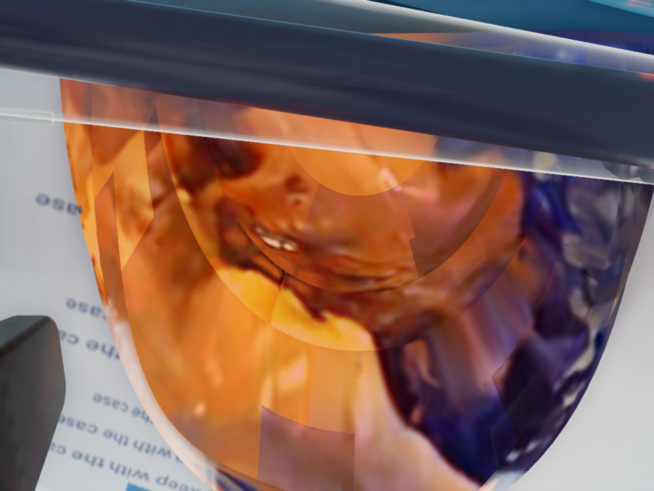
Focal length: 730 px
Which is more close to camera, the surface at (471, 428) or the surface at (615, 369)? The surface at (471, 428).
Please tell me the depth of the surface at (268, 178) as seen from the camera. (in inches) 3.1 inches.
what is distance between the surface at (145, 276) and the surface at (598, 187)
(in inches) 2.0 inches.
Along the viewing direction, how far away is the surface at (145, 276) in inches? 3.1 inches.
